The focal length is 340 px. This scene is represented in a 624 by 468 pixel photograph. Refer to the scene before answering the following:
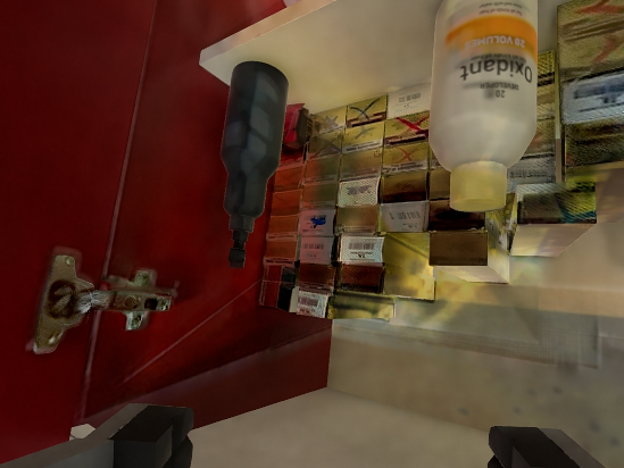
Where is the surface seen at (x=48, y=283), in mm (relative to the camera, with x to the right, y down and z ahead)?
(-159, 30, 212)

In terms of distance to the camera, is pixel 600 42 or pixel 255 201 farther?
pixel 255 201

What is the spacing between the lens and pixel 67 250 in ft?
0.738

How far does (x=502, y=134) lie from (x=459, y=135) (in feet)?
0.078

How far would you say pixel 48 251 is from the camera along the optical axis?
0.702 ft

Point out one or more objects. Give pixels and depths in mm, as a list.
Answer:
- dark grey spray bottle (244, 145): 308 mm
- white oxidant bottle (483, 70): 199 mm

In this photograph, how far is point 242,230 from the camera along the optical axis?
31.6cm

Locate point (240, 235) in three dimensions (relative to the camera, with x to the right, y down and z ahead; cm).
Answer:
(-6.5, 0.2, 31.6)

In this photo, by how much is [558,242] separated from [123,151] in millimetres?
365

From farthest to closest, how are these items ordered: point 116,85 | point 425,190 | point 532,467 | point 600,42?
1. point 425,190
2. point 116,85
3. point 600,42
4. point 532,467

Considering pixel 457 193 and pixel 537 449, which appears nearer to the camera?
pixel 537 449

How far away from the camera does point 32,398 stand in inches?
8.15

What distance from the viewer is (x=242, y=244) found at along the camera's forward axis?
1.046 ft

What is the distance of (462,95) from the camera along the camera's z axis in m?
0.203

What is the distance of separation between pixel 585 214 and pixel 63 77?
35.0cm

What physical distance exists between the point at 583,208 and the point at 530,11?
13.1 cm

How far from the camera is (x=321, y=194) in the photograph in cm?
37.4

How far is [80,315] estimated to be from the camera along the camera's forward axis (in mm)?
229
